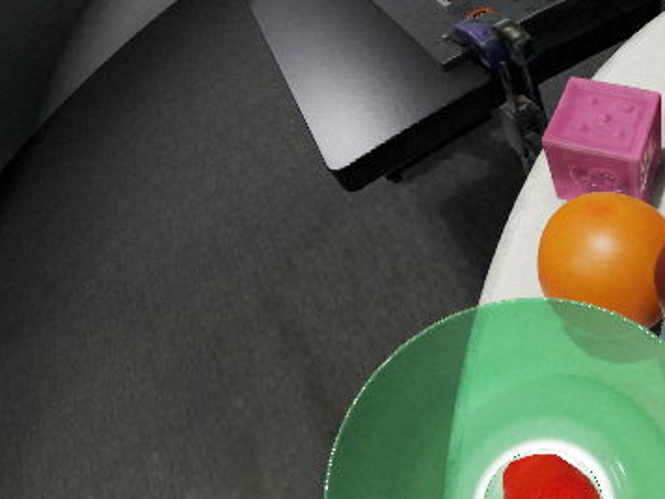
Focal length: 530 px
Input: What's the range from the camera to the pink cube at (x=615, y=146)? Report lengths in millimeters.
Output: Approximately 239 mm.
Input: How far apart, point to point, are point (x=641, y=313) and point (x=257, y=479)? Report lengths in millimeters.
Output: Approximately 1535 mm.
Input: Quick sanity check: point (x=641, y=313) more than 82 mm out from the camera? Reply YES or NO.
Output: YES.
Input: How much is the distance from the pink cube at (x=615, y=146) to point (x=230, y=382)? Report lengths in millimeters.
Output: Approximately 1686 mm.
